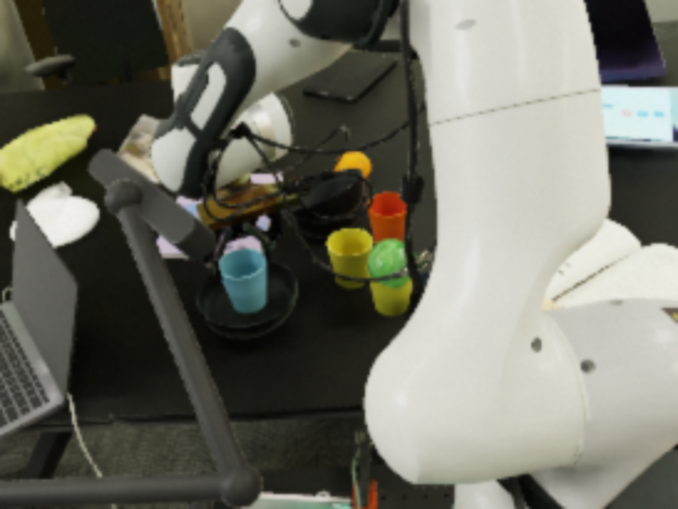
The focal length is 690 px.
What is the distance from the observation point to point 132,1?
8.046ft

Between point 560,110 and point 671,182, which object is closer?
point 560,110

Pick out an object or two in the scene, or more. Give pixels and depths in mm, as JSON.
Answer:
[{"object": "open laptop", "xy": [23, 378], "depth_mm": 1063}, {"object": "blue cup", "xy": [237, 264], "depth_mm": 1128}]

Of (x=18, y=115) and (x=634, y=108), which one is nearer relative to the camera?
(x=634, y=108)

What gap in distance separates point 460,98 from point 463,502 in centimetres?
32.2

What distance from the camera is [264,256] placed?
109.5 centimetres

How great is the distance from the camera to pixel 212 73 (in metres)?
0.688

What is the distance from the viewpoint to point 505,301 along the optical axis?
42.8 cm

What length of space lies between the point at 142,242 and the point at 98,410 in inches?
21.64

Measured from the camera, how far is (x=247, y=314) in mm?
1164

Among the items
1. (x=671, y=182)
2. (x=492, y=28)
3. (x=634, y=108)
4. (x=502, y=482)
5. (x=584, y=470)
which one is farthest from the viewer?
(x=634, y=108)

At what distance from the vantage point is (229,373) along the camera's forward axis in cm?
106.5

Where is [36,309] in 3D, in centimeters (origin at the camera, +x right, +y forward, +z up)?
(-49.5, 110.5, -8.9)

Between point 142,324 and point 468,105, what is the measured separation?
0.872 meters

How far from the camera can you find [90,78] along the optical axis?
2480 mm

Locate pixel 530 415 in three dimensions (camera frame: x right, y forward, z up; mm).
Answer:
(119, 433, -101)

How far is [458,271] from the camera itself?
44.8cm

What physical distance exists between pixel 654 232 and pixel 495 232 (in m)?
0.973
